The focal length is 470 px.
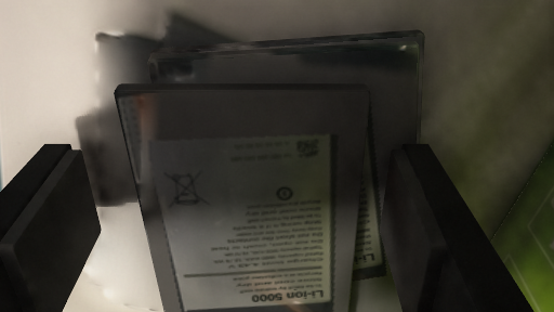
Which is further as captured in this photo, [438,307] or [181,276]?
[181,276]

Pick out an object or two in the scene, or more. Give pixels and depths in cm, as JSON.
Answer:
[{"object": "phone battery", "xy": [265, 204], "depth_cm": 12.3}]

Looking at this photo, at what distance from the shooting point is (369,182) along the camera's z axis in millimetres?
126

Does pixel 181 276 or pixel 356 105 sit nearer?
pixel 356 105

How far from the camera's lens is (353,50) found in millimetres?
108

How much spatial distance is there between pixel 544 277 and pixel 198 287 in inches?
3.67

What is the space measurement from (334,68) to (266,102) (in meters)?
0.018

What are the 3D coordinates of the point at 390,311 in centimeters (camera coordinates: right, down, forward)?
(3.7, 5.0, 15.2)

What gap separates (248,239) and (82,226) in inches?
1.68

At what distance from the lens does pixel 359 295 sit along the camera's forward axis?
0.148 metres

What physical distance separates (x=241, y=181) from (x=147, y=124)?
1.07 inches

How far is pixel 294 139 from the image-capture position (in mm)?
114

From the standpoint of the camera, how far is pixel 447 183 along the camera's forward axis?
0.340 feet

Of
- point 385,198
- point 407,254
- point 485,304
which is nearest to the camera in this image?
point 485,304

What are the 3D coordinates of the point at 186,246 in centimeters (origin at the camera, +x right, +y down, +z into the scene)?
(-2.5, 2.5, 13.1)

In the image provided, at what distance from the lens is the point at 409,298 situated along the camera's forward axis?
0.102 meters

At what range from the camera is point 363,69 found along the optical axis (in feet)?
0.361

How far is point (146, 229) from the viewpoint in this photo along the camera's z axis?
12.8cm
